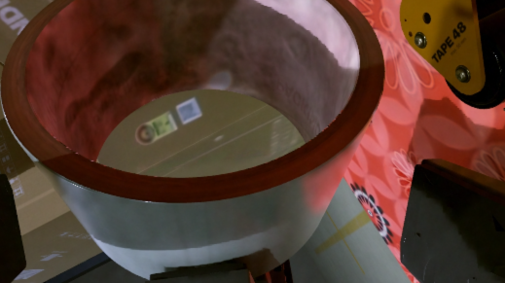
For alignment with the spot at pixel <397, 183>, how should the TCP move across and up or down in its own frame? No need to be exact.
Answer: 0.21 metres right, then 0.09 metres down
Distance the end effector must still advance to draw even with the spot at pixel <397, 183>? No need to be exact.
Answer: about 0.31 metres
